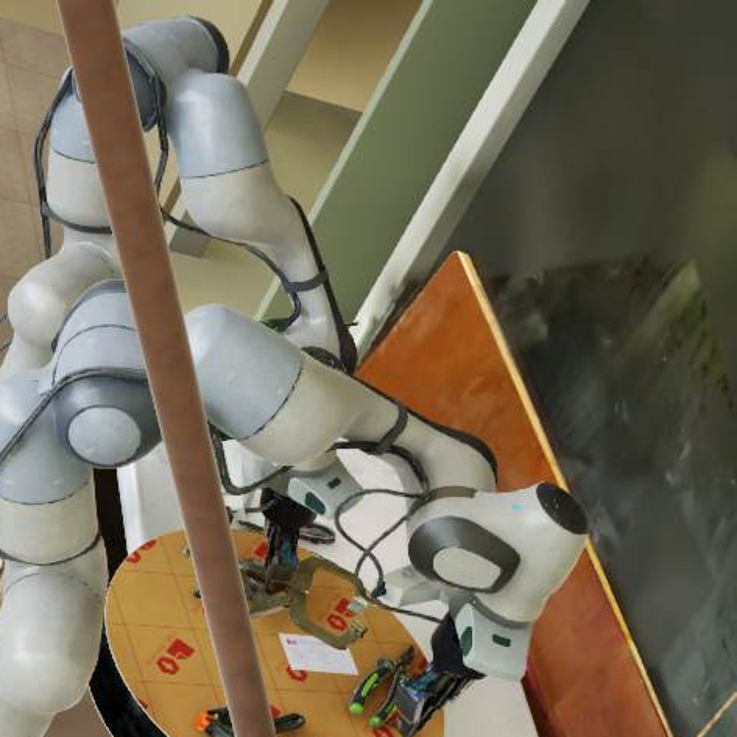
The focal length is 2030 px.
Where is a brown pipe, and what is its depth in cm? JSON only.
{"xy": [144, 268], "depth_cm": 150.4}
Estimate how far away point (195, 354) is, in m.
1.92
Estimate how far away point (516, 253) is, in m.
3.38
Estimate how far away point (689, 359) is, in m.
2.89
